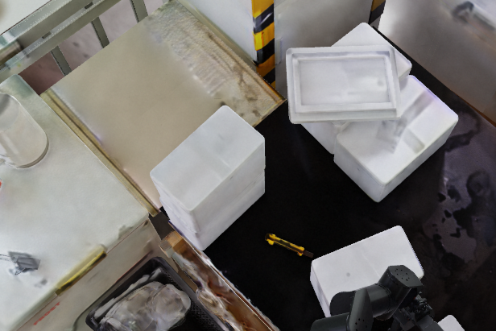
Find the distance between the sealed foam box located at (225, 159) and the camera. (in m)
=> About 1.79 m
At what distance from the camera does the loose foam lid located at (319, 95) appear, in m?
=> About 2.05 m
The sealed foam box located at (225, 159) less wide than 0.2 m? Return a boolean.
=> False
What is the width of the loose foam lid located at (319, 95), in m?
=> About 0.34 m
